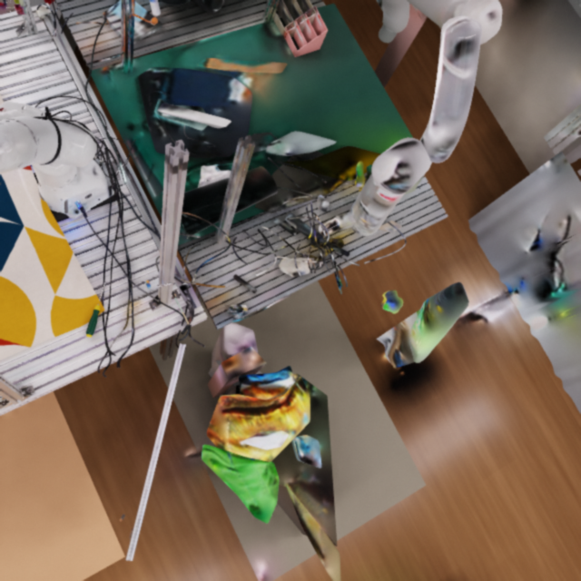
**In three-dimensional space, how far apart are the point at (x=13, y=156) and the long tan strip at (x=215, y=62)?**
Around 1.07 m.

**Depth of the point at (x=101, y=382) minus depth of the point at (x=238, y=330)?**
Around 0.33 m.

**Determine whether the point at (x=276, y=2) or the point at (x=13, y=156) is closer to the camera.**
The point at (x=13, y=156).

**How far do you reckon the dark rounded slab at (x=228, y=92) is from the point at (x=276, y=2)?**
Around 0.37 m.

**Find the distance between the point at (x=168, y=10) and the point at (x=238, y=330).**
Around 1.17 m.

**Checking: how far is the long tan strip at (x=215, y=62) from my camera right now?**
Around 2.16 m.

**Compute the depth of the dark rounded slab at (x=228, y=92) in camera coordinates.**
Around 2.13 m.

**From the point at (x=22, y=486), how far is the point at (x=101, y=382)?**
Around 0.46 m.

